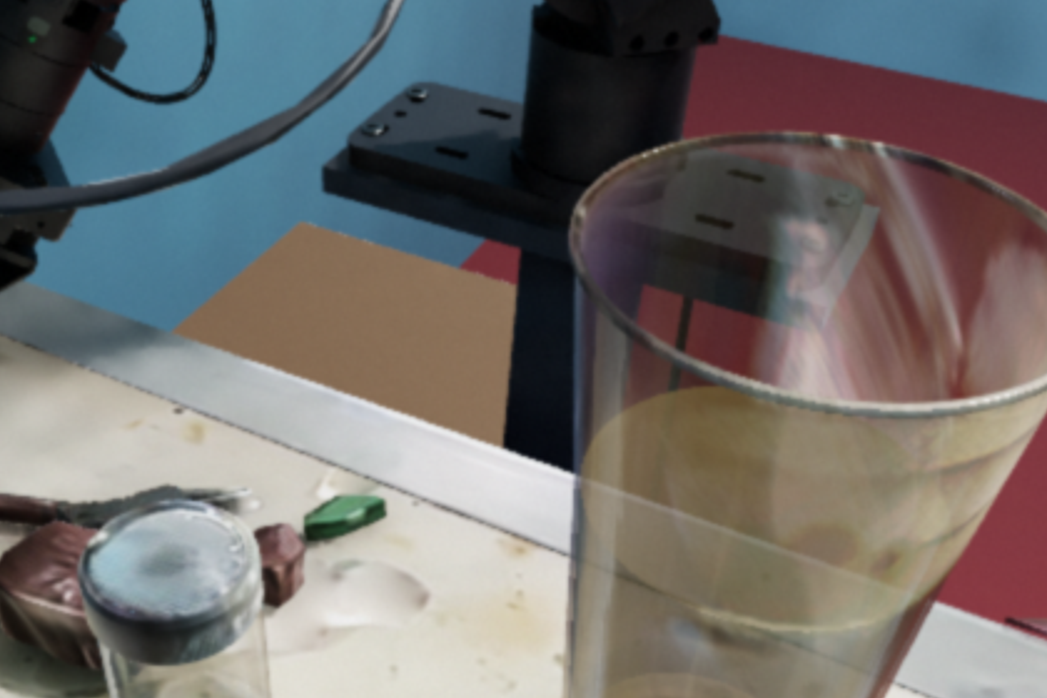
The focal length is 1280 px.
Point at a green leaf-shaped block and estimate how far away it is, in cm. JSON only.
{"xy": [337, 512], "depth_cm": 38.9}
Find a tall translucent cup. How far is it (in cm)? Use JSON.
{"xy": [774, 377], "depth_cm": 28.2}
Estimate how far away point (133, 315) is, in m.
1.39
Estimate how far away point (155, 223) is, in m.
1.37
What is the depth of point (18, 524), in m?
0.40
